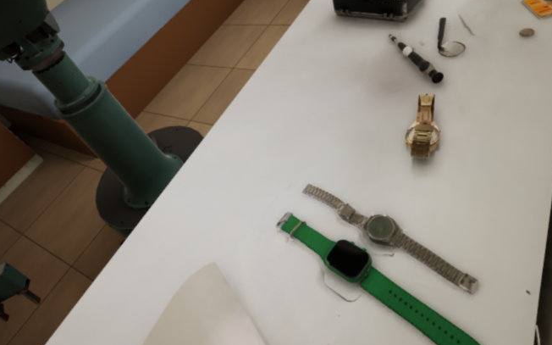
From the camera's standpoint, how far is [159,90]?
2.25 m

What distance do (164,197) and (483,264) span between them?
0.45 m

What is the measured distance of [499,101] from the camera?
0.51 meters

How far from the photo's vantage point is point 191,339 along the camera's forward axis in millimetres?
366

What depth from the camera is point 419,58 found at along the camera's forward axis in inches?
23.22

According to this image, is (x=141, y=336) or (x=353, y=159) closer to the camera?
(x=141, y=336)

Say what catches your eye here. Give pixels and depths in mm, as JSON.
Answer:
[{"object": "green smartwatch", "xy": [455, 343], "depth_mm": 352}, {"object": "orange battery blister card", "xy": [537, 5], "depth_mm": 609}, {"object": "silver metal strap watch", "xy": [383, 227], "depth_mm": 435}, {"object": "thin round disc", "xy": [450, 50], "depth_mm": 604}, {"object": "gold watch", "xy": [420, 131], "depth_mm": 467}]

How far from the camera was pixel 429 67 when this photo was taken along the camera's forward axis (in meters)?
0.57

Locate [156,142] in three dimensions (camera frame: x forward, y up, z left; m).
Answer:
(1.476, 0.121, 0.489)

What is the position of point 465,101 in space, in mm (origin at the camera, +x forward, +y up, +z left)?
(531, 103, -272)

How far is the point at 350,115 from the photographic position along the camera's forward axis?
0.58m

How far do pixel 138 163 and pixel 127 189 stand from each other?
0.15 metres

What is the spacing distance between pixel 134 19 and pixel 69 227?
1170 millimetres

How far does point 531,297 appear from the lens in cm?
36.1

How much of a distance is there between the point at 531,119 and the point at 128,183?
1120 mm

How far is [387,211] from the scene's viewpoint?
1.509 feet

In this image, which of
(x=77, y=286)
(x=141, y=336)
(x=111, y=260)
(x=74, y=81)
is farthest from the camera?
(x=77, y=286)

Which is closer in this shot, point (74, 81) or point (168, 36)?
point (74, 81)
